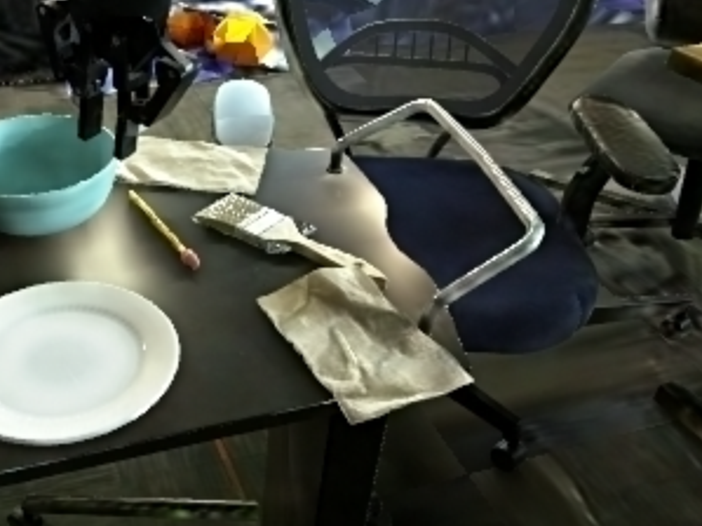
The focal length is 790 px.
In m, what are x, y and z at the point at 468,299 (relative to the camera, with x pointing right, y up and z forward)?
(0.153, -0.053, 1.156)

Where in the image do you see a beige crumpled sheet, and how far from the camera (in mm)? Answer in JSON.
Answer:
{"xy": [360, 360], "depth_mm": 636}

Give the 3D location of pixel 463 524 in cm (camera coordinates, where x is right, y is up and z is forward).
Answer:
(18.1, -45.0, 138.2)

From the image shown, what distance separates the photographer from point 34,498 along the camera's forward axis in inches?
46.07

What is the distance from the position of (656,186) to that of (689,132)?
611 mm

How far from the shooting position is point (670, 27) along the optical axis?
196.7 centimetres

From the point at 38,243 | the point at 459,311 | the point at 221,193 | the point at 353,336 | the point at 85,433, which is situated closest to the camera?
the point at 85,433

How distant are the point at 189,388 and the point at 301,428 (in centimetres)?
28.0

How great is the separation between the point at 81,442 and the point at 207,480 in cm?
88.1

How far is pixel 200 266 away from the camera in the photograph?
0.726 metres

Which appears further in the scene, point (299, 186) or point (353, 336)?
point (299, 186)

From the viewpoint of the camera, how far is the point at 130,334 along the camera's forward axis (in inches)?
24.85

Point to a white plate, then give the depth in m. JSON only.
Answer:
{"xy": [69, 372], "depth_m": 0.587}

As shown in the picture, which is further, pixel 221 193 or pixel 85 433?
pixel 221 193

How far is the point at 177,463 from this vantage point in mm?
1394

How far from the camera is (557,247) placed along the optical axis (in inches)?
50.22

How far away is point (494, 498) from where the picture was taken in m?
1.438

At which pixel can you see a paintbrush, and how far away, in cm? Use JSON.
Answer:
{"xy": [273, 240], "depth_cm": 75.3}

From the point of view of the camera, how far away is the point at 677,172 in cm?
115.4

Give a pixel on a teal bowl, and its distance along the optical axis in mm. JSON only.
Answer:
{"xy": [34, 151], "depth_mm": 810}

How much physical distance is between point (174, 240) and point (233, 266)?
0.063 metres
